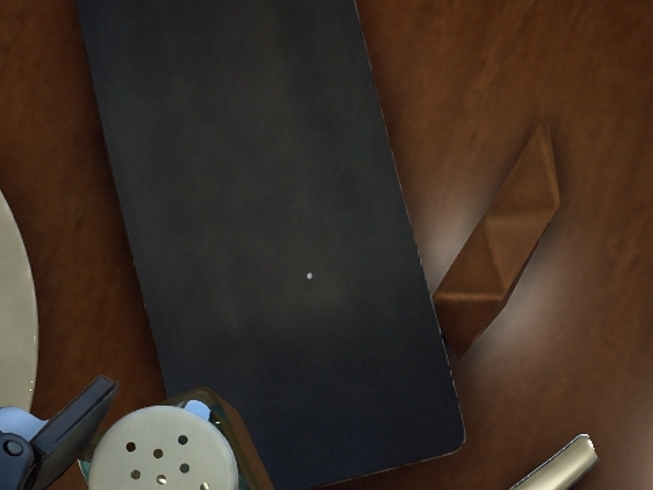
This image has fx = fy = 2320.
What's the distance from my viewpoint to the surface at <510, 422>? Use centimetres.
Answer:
84.0
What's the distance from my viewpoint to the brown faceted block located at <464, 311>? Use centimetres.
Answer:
83.0
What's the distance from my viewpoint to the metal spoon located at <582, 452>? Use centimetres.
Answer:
83.4
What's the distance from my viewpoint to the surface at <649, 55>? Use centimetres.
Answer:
85.3
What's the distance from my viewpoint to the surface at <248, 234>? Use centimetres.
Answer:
84.4
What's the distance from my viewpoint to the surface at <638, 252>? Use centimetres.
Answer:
84.5
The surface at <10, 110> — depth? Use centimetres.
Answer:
86.6
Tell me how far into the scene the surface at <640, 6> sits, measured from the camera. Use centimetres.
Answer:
85.5
